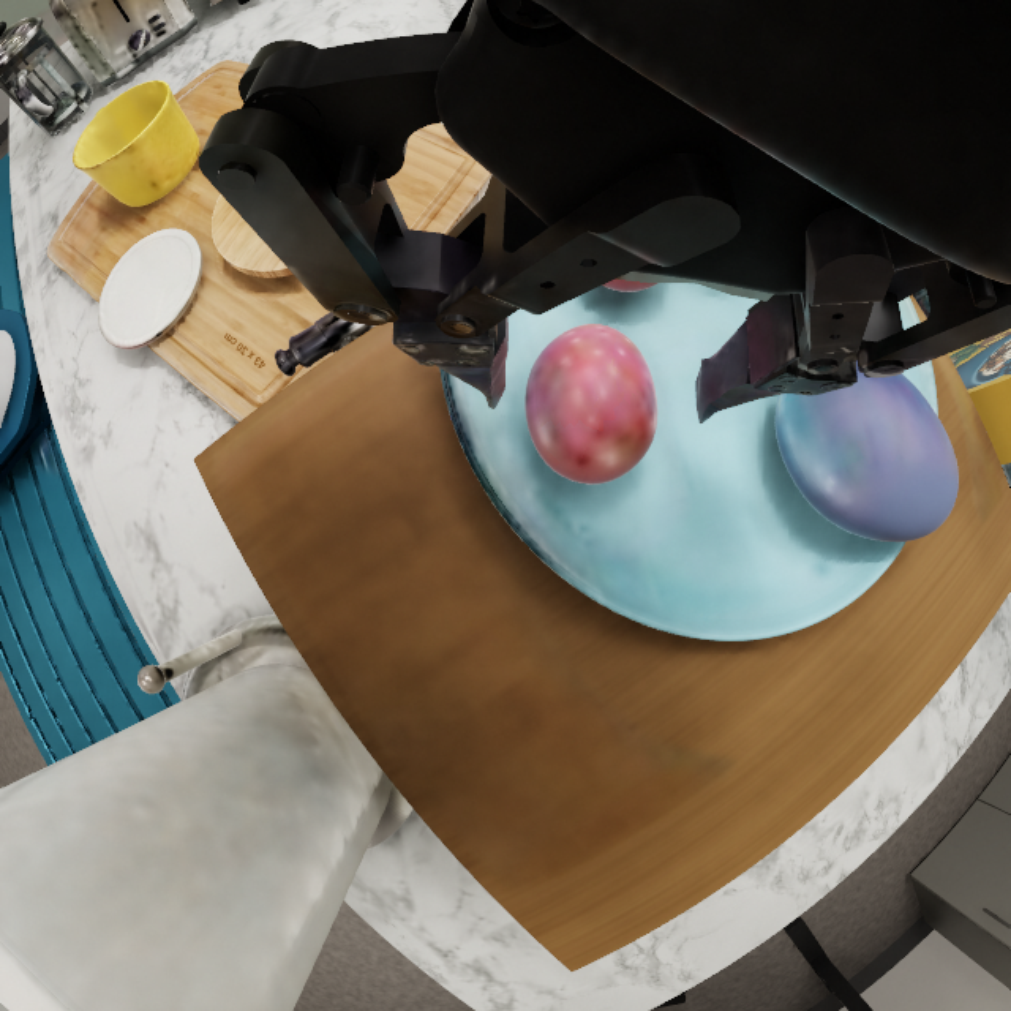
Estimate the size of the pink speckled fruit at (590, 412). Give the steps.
True span: about 6.0 cm
Opposite edges: (590, 324), (590, 484)
Span in the image = 484 - 324 = 160 px
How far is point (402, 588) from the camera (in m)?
0.208
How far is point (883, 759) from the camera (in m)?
0.334
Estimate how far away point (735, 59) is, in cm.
1.8
